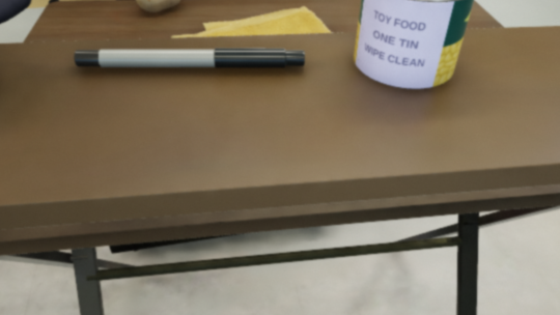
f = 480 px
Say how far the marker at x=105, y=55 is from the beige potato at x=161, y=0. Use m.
0.397
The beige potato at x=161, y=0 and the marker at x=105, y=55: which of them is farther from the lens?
beige potato
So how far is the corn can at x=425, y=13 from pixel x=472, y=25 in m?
0.456
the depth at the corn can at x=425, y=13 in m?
0.248
